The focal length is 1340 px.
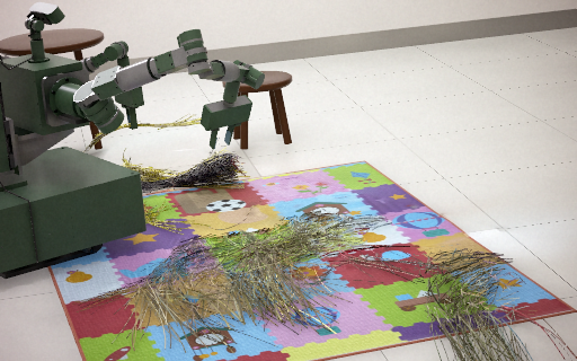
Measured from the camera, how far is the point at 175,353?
342.2cm

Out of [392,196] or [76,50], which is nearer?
[392,196]

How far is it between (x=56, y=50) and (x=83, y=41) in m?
0.13

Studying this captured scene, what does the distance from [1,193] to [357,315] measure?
1.21m

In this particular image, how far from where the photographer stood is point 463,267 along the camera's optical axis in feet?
12.45

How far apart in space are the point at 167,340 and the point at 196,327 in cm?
10.1

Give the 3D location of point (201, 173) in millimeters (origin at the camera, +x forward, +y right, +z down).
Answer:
(4739, -308, -26)

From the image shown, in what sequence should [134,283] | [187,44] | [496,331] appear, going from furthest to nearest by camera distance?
[134,283]
[187,44]
[496,331]

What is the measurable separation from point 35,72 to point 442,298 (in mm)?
1397

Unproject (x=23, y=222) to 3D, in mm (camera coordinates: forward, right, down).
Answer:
(3970, -784, 125)

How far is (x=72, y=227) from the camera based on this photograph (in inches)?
160.35

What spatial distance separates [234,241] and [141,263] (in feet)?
0.98

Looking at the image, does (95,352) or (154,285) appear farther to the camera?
(154,285)

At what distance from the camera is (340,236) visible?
4.17m

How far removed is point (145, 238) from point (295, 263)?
0.59 metres

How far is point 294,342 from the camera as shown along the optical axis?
11.263ft

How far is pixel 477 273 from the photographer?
3782mm

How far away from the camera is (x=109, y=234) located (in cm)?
415.5

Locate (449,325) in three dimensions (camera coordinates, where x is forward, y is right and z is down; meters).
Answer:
(3.426, 0.409, 0.369)

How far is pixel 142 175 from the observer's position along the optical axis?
16.185 ft

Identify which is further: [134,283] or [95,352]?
[134,283]

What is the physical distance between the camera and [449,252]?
13.094 ft

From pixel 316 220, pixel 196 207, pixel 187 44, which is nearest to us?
pixel 187 44
